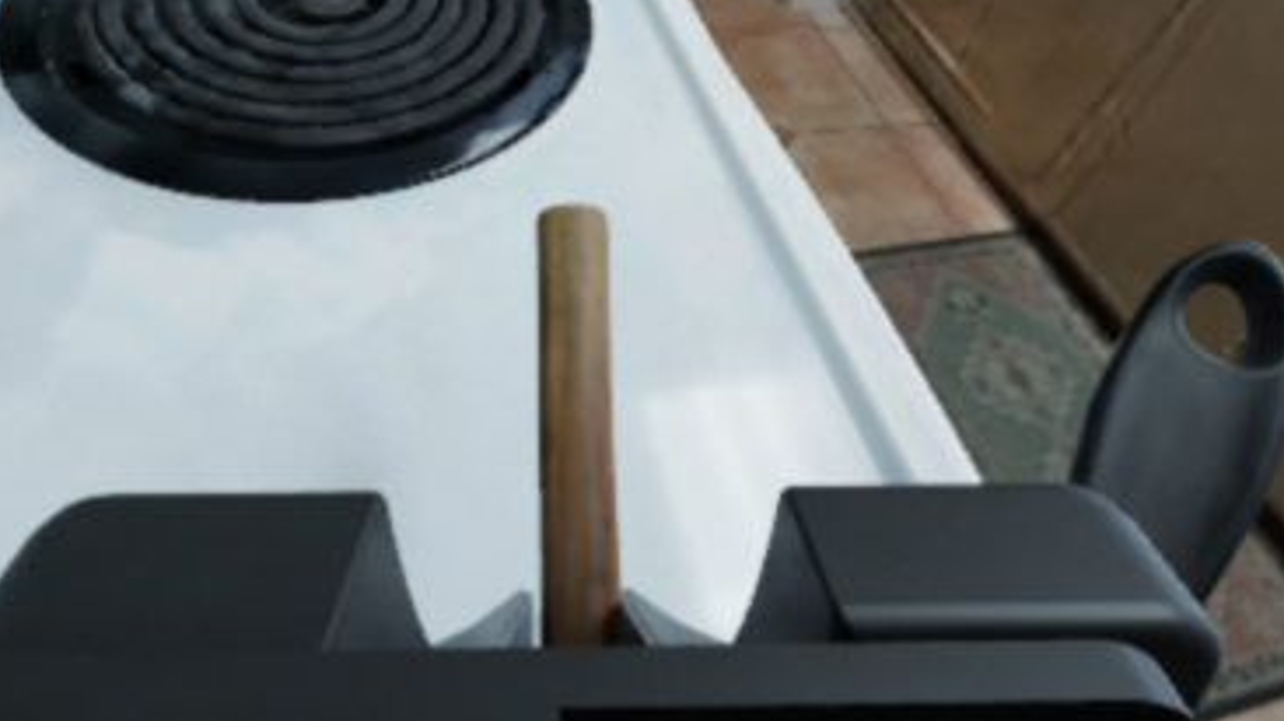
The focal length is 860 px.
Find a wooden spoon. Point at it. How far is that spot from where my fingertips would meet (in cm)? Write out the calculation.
Where the fingertips would meet: pixel (571, 610), depth: about 15.4 cm
Wooden spoon: pixel (565, 316), depth: about 16.0 cm
Ahead = object depth - fingertip depth = 16.0 - 15.4 = 0.6 cm
Right of the fingertips: about -0.1 cm
Down from the fingertips: about -5.2 cm
Distance = sqrt(ahead^2 + right^2 + down^2) = sqrt(0.6^2 + (-0.1)^2 + (-5.2)^2) = 5.2 cm
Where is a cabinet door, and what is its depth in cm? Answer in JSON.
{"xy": [1051, 26], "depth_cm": 152.5}
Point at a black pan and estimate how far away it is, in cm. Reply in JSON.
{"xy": [1187, 435], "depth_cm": 16.7}
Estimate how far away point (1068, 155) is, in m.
1.49
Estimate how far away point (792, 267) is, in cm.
30.1
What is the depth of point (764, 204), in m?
0.32
